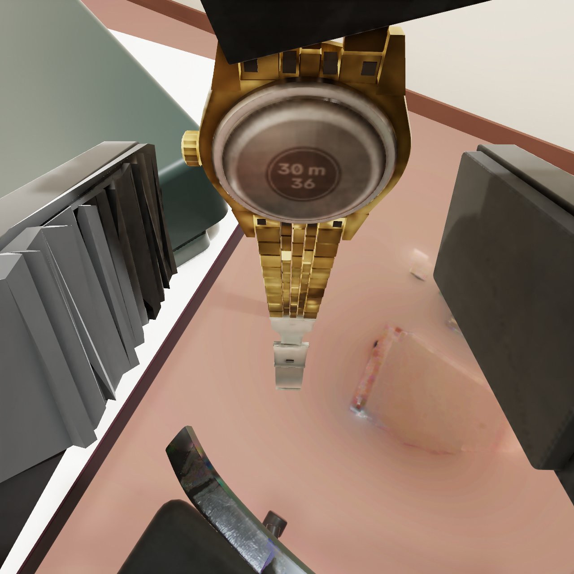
Tell me whether the spot at [9, 119] is left or right of the end effector.
Answer: Left, as far as I can tell.
Tell me whether the spot at [77, 71] is left or right of the end effector.
Answer: Left, as far as I can tell.
my fingertips and the spot at [296, 266]: how far apart, in inches?
Answer: That's about 0.8 in.
Would the gripper still be short of the spot at [9, 119] after advancing 20 in in the direction it points? (Y/N)
Answer: N
How far forward of the tool tip is the spot at [77, 71], along the tool axis, in inches?
Answer: That'd be 14.2 in.
